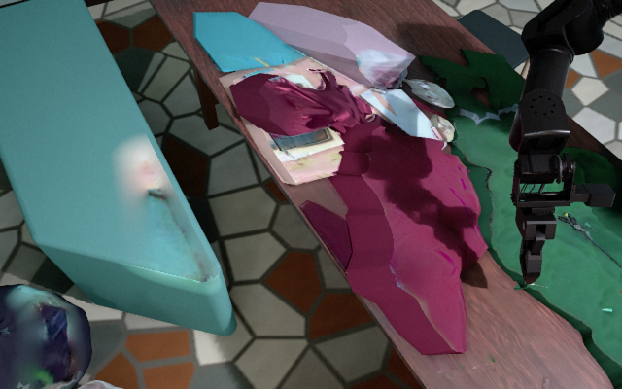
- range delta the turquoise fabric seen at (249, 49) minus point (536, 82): 0.53 m.
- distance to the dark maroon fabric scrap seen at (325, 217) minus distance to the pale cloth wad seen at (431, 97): -0.20 m.
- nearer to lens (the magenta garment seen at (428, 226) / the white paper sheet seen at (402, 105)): The magenta garment.
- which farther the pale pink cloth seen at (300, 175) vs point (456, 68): Point (456, 68).
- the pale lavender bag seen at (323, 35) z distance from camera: 1.40 m.
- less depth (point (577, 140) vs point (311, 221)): Point (311, 221).
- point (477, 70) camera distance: 1.46 m.
